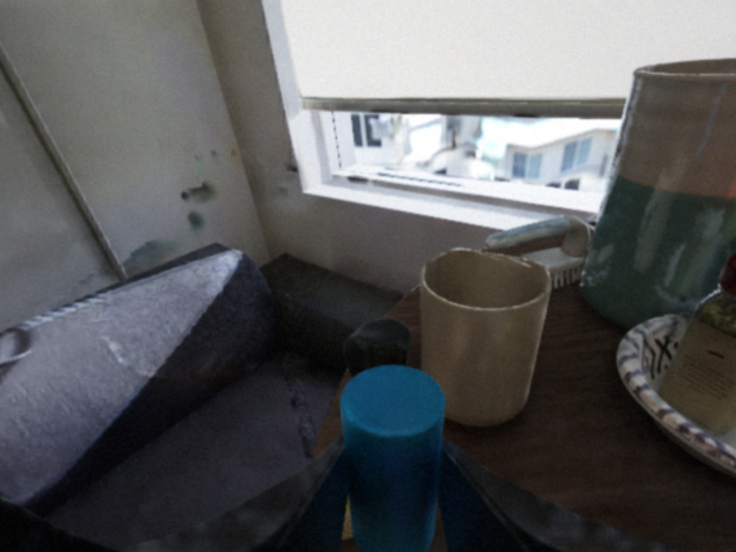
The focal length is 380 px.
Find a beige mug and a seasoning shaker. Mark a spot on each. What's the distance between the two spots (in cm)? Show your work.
Beige mug: at (473, 366), depth: about 22.9 cm
Seasoning shaker: at (714, 389), depth: about 23.0 cm
Gap in the image plane: about 14.7 cm
Depth gap = 23.0 - 22.9 = 0.1 cm
Distance = sqrt(gap in the image plane^2 + depth gap^2) = sqrt(14.7^2 + 0.1^2) = 14.7 cm
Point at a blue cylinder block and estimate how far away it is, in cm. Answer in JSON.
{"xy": [381, 420], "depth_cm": 9.8}
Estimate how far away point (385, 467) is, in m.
0.099
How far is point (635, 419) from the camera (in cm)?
26.3
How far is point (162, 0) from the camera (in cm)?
115.1
